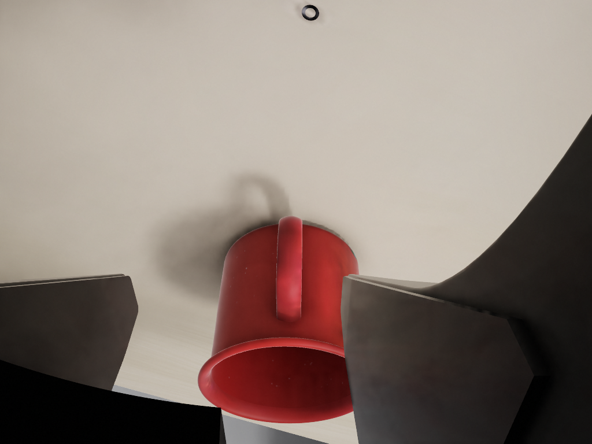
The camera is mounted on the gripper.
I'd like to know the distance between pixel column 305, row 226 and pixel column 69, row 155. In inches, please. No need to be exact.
The estimated distance from pixel column 69, row 155 to pixel column 305, row 226 is 5 inches.
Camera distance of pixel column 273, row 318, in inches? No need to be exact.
Measured from the camera, pixel column 273, row 318 is 10 inches away.
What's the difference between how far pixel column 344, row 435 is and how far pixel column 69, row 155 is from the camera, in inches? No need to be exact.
Seen from the camera, pixel column 344, row 435 lies further off than pixel column 69, row 155 by about 10 inches.
